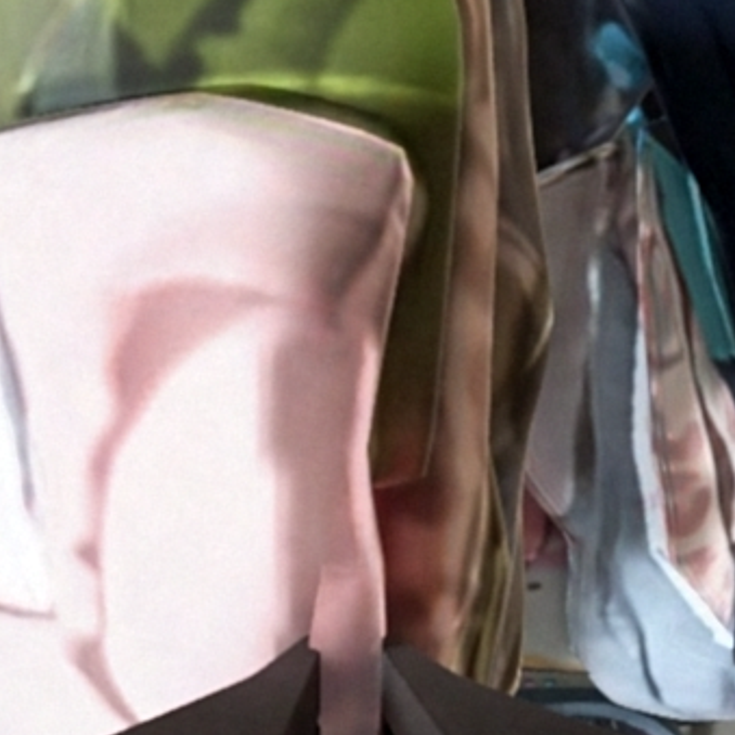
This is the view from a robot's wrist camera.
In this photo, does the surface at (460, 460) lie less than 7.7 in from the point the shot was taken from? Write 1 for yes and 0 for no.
1
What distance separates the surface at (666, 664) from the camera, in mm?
351 mm
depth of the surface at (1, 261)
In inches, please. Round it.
5 in
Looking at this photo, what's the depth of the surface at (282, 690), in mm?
79 mm
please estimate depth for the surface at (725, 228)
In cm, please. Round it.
28 cm
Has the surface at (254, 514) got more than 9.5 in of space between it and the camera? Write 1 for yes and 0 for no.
0
